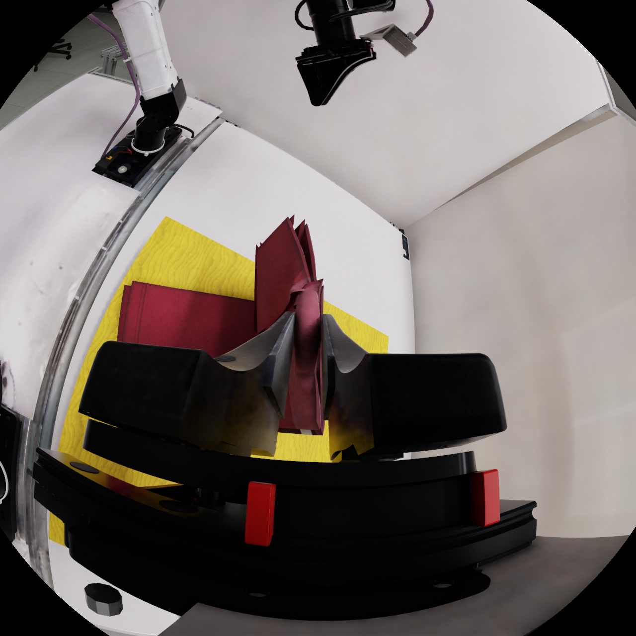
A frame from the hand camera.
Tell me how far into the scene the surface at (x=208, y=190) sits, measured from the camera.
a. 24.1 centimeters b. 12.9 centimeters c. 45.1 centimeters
c

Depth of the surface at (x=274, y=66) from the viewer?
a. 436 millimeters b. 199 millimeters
a

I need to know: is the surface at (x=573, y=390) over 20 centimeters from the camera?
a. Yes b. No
a

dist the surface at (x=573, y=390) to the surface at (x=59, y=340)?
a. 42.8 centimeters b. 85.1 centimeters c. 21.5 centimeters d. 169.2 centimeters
b

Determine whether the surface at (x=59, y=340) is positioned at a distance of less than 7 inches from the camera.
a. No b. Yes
a

